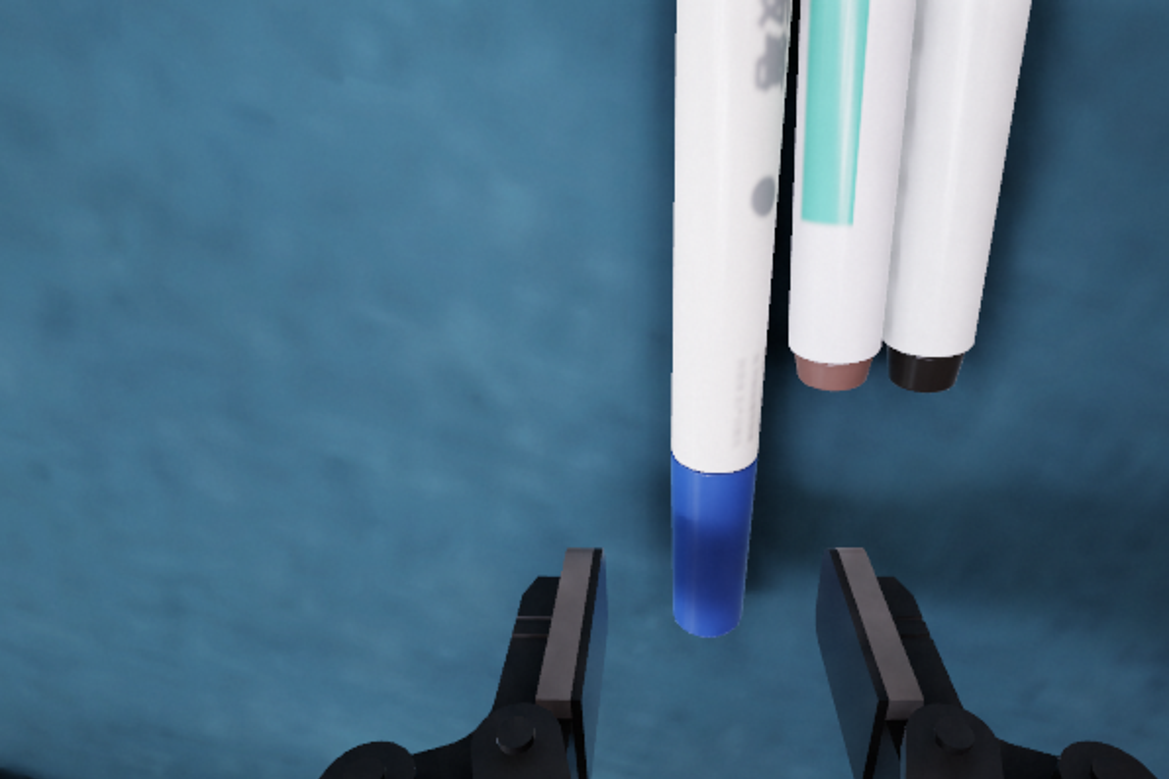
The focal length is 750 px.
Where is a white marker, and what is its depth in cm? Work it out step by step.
Location: (862, 97)
Endpoints: (794, 191), (896, 196)
Apparent size = √((896 − 794)² + (196 − 191)²) = 102 px
Physical size ≈ 1.6 cm
Distance from the camera = focal length × physical size ÷ apparent size = 750 × 1.6 ÷ 102 = 11.8 cm
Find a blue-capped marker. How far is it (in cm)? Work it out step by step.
Location: (730, 132)
Endpoints: (674, 234), (774, 236)
Apparent size = √((774 − 674)² + (236 − 234)²) = 100 px
Physical size ≈ 1.6 cm
Distance from the camera = focal length × physical size ÷ apparent size = 750 × 1.6 ÷ 100 = 12.0 cm
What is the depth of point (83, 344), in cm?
14.6
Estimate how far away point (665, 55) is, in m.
0.121
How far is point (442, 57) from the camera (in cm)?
12.2
